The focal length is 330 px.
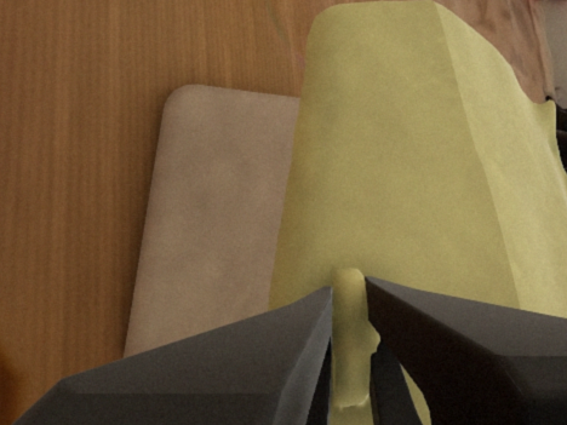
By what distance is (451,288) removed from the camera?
101 mm

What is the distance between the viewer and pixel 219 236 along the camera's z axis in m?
0.229

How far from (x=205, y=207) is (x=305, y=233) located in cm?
13.5

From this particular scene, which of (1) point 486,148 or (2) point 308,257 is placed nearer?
(2) point 308,257

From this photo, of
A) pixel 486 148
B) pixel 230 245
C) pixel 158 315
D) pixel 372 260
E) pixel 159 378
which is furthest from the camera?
pixel 230 245

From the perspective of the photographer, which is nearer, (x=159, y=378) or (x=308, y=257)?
(x=159, y=378)

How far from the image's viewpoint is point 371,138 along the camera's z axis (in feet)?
0.368

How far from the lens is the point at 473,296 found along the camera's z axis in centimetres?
10.1

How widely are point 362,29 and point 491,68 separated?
9.6cm

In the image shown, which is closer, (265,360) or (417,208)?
(265,360)

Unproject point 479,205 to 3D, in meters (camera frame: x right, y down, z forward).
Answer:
(0.070, -0.003, 0.110)

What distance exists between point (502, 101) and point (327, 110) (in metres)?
0.115

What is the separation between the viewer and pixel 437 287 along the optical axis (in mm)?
101

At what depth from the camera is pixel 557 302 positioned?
13.4cm

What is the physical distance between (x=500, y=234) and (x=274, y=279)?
0.261ft

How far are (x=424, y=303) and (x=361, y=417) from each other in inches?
2.35

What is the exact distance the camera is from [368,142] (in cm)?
11.2

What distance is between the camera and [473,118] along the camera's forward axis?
0.126 metres

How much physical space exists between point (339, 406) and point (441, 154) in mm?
87

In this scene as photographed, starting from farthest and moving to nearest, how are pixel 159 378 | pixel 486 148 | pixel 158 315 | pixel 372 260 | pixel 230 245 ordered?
pixel 230 245 → pixel 158 315 → pixel 486 148 → pixel 372 260 → pixel 159 378

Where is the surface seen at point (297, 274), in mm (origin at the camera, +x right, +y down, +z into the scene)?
(5, 18, 101)

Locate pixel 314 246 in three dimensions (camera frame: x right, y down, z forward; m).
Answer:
(0.010, 0.010, 0.102)

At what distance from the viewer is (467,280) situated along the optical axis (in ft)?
0.336
